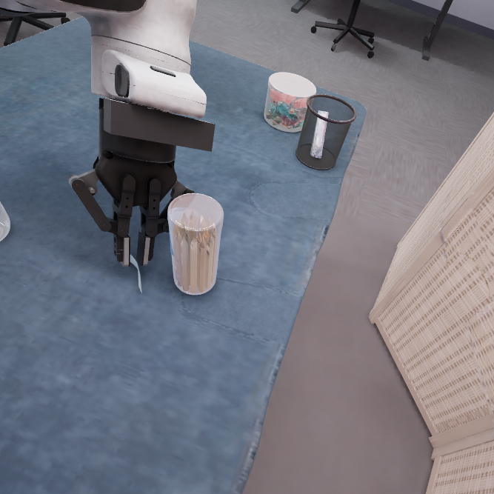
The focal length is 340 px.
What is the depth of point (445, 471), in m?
1.00
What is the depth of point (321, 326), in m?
1.32
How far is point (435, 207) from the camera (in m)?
1.27
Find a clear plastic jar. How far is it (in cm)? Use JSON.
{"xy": [278, 115], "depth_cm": 66.9}
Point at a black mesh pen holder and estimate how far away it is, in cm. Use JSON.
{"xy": [319, 138], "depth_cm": 59.1}
